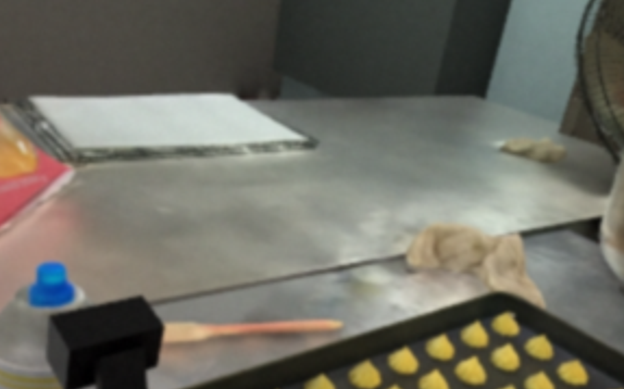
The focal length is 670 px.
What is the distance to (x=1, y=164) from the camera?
3.277 feet

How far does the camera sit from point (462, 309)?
0.88 meters

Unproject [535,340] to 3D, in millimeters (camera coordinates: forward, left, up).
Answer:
(842, -278, -183)

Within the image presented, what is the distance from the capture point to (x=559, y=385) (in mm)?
785

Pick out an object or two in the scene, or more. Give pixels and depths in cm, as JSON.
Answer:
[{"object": "white paper sheet", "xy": [203, 111], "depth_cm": 166.1}, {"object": "beige cloth", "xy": [457, 242], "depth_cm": 106.8}]

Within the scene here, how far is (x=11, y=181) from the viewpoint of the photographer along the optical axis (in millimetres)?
997

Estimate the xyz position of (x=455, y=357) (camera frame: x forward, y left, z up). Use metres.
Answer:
(0.805, -0.172, -0.198)

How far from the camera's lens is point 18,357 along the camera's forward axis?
0.990 ft

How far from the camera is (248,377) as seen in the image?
66.4cm

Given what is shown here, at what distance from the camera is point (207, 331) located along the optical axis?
0.77m

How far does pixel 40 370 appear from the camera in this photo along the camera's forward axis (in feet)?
0.98
